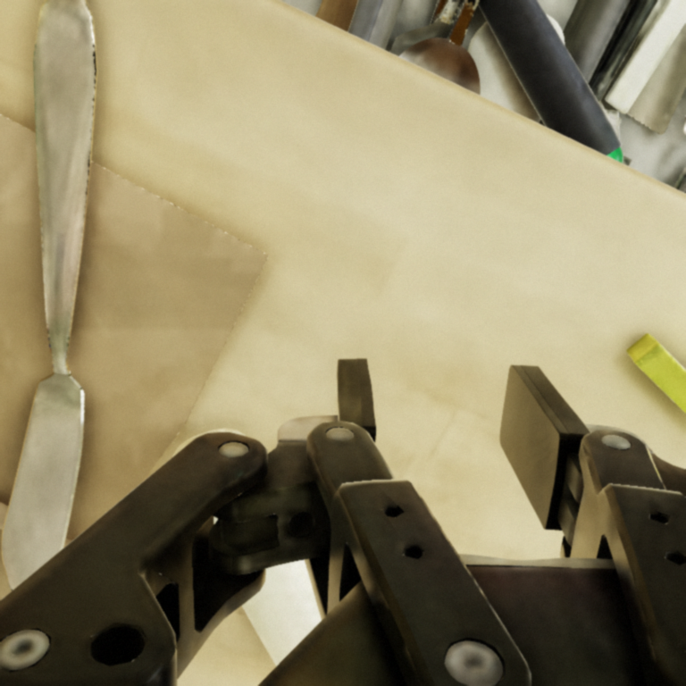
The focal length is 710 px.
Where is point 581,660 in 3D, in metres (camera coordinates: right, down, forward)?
(0.027, 0.036, 0.081)

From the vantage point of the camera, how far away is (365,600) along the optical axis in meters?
0.091

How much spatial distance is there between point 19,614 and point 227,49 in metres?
0.163

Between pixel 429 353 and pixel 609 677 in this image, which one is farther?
pixel 429 353

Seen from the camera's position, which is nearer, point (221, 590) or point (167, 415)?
point (221, 590)

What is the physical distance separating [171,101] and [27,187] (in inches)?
2.03

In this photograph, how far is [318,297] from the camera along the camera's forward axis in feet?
0.746

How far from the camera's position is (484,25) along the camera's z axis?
1.177 feet

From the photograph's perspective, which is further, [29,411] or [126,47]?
[29,411]

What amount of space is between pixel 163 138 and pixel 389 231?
0.073m

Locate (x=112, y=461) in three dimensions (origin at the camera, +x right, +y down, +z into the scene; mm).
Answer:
(-82, 42, 253)

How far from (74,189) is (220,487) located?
13.4cm

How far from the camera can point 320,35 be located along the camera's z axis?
0.643 ft

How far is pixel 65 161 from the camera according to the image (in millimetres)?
205

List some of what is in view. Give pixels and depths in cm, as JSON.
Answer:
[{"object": "silver spreader knife", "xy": [62, 120], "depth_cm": 20.1}, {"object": "yellow rectangular stick", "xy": [661, 369], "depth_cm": 22.4}]

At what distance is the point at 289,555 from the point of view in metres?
0.123

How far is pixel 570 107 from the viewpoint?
341 millimetres

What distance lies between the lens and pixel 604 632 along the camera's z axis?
8.5cm
